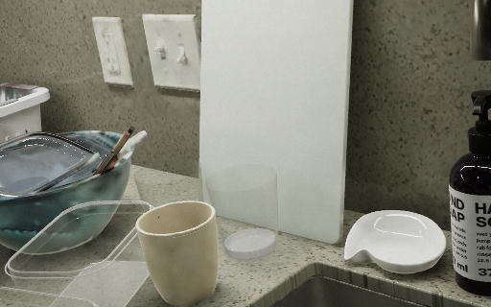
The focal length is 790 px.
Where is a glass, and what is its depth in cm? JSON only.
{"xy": [231, 200], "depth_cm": 94.7}
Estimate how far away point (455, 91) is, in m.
0.906
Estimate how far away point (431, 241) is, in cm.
93.4
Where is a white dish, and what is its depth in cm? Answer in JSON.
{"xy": [415, 245], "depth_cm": 94.8}
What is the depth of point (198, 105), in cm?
121.4
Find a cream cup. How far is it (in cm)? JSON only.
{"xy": [184, 225], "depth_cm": 94.0}
